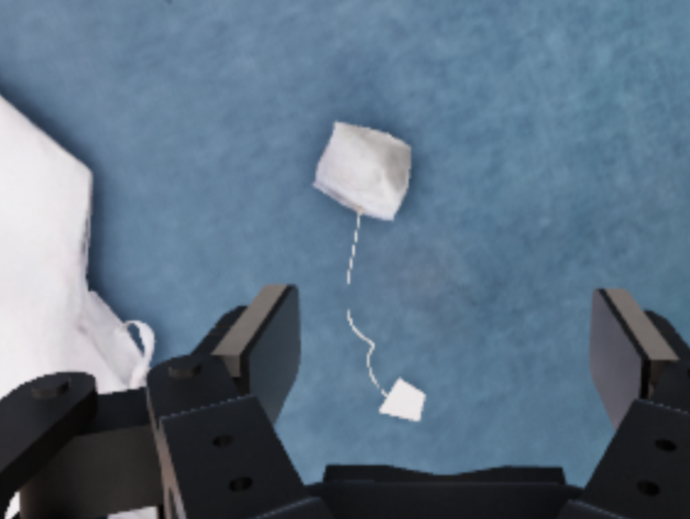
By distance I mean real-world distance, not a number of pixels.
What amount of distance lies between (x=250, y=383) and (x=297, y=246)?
0.828ft

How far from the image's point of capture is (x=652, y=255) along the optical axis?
34.4 cm

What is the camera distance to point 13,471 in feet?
0.31

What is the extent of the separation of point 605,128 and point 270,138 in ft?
0.59

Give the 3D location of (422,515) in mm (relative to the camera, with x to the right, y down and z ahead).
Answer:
(10, 29, 80)

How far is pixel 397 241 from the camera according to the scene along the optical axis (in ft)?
1.19

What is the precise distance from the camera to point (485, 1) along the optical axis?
1.035 ft

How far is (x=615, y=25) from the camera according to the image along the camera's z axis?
12.15 inches

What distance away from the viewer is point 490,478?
0.09 metres

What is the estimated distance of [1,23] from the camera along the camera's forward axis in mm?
359

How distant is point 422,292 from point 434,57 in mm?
131

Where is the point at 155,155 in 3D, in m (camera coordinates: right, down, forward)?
(-0.100, -0.059, 0.369)

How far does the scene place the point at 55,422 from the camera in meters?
0.10

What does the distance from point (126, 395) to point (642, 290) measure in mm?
308
